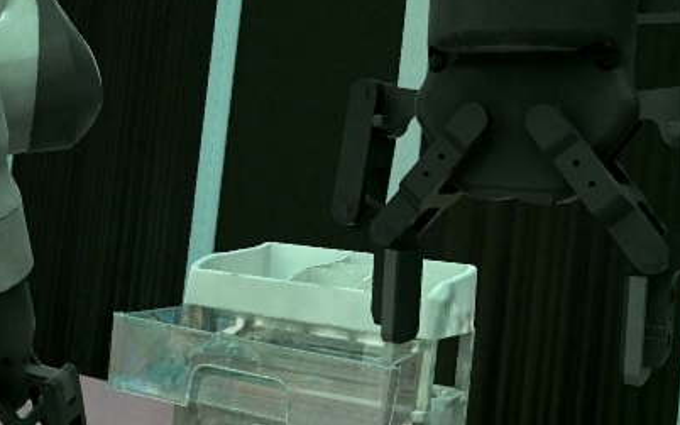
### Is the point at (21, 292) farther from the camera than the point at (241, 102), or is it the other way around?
the point at (241, 102)

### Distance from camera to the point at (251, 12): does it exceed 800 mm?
yes

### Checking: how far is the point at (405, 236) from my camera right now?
350 mm

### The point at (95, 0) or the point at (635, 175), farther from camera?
the point at (95, 0)

